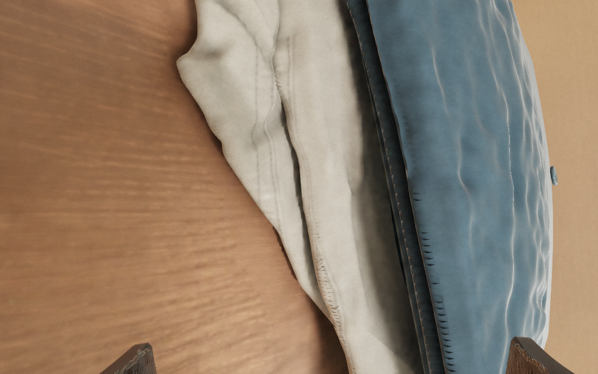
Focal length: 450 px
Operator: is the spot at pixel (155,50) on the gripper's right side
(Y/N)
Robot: N
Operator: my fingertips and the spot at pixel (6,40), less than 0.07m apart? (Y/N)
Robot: N
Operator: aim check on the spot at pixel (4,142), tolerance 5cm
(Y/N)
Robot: N
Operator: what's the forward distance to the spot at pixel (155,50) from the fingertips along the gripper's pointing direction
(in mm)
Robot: 122mm forward.
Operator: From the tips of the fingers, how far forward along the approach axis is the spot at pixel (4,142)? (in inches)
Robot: 2.4in.
